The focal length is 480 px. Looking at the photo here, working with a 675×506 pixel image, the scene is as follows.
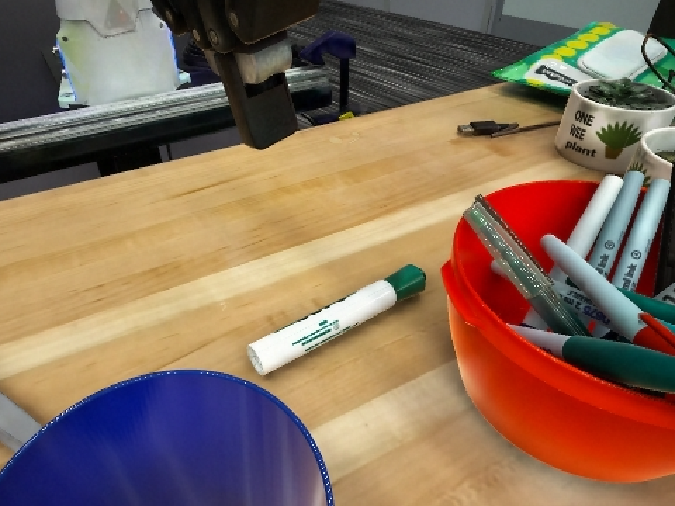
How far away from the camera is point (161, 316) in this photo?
28.1 cm

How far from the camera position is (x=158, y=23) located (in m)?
0.625

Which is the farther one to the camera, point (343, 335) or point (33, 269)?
point (33, 269)

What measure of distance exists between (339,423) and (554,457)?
91mm

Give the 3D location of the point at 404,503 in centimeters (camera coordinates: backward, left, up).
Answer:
(-20.2, -2.7, -10.5)

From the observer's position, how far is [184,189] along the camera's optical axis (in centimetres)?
39.8

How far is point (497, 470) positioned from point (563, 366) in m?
0.081

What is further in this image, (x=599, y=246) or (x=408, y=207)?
(x=408, y=207)

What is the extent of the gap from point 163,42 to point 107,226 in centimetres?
39.4

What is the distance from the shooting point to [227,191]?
0.396 m

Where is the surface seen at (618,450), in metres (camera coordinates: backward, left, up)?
(-0.173, -0.096, -0.068)

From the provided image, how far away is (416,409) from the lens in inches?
9.39

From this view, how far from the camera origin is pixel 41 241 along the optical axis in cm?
33.6

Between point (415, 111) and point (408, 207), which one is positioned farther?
point (415, 111)

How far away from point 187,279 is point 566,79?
482 mm

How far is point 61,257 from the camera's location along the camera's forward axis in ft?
1.054

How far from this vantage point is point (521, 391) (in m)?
0.180
